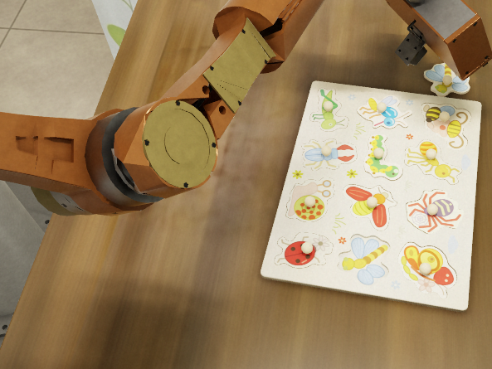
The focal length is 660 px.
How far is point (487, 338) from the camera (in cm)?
67.3
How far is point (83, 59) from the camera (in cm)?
200.0
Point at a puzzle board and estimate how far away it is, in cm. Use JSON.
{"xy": [358, 269], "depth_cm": 71.9}
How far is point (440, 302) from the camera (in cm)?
69.0
